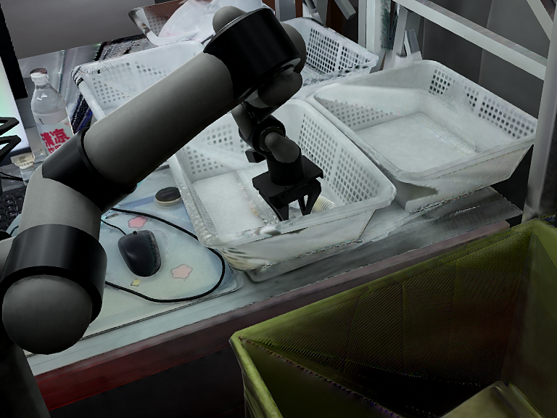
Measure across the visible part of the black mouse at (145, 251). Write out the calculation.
True size ≈ 6.1 cm
Edge pixels: (123, 259), (158, 248)
Apparent size = sqrt((158 - 123)^2 + (259 - 248)^2) = 37 px
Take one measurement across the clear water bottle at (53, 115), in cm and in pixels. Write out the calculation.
True size ≈ 6.3 cm
Edge pixels: (34, 121), (67, 111)
Apparent size = sqrt((67 - 34)^2 + (121 - 111)^2) = 34 px
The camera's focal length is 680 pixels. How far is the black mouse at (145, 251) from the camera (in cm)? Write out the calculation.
Depth = focal length * true size / apparent size = 680 * 6.1 / 37 = 112.1 cm
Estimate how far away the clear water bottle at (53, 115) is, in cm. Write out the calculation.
Depth = focal length * true size / apparent size = 680 * 6.3 / 34 = 126.0 cm
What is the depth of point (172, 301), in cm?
106.2
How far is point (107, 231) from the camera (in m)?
1.224
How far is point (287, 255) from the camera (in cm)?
112.2
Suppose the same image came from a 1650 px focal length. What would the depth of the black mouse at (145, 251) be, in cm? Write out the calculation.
Depth = focal length * true size / apparent size = 1650 * 6.1 / 37 = 272.0 cm
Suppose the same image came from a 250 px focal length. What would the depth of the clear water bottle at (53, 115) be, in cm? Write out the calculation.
Depth = focal length * true size / apparent size = 250 * 6.3 / 34 = 46.3 cm
